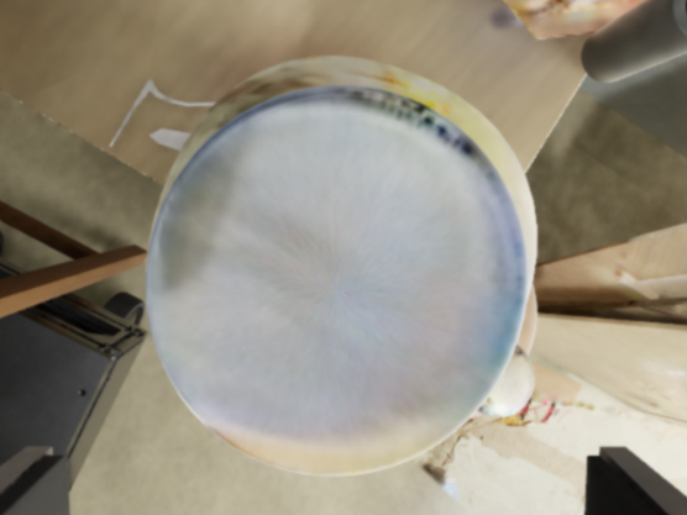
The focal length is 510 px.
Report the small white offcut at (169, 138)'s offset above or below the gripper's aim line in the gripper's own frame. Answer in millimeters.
Up by 72 mm
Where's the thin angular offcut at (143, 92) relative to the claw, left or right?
Left
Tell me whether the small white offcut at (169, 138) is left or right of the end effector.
Left
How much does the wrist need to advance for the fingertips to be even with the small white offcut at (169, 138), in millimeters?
Approximately 178 mm
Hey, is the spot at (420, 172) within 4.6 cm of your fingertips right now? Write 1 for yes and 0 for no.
0
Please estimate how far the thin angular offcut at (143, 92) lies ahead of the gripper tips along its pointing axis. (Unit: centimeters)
Approximately 17.8 cm
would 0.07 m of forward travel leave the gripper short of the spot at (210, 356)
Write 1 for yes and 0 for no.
0
